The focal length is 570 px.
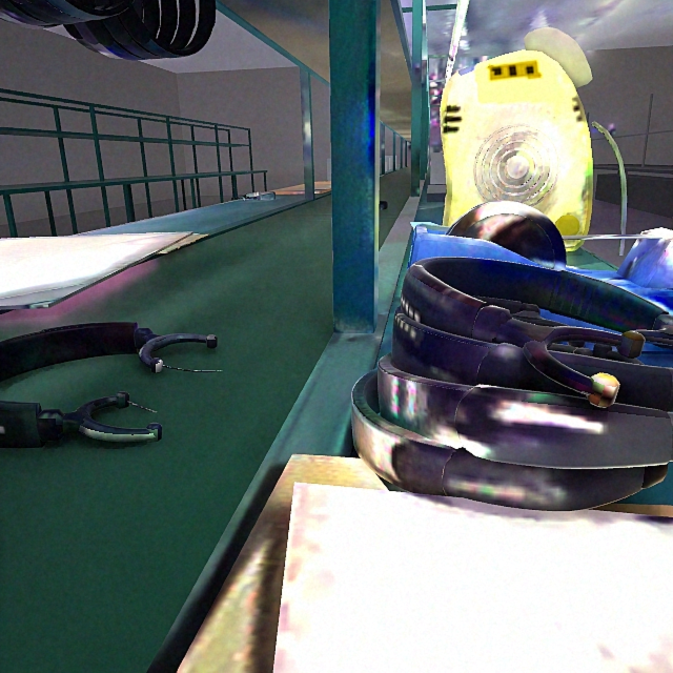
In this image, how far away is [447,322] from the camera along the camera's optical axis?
27.7 cm

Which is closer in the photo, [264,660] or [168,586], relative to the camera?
[264,660]

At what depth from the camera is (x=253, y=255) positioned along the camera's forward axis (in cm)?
105.1

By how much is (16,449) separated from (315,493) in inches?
8.29

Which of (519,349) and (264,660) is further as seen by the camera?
(519,349)

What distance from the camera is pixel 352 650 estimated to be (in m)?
0.17

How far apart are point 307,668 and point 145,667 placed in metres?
0.07

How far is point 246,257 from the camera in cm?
103.0

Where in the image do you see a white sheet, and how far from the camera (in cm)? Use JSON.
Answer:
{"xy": [31, 268], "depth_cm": 88.6}

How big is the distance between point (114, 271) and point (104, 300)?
12.6cm

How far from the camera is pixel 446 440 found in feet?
0.81

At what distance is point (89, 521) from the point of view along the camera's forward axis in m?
0.27

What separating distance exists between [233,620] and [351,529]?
55mm

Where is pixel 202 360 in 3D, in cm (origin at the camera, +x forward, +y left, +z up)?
(49.3, 11.6, -2.1)

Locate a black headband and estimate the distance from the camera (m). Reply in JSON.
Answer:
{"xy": [87, 337], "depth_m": 0.501}

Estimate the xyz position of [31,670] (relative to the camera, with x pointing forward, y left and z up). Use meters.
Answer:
(0.193, 0.103, -0.113)

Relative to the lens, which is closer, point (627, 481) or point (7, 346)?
point (627, 481)

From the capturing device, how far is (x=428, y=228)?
51.2 cm

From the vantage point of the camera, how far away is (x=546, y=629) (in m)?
0.18
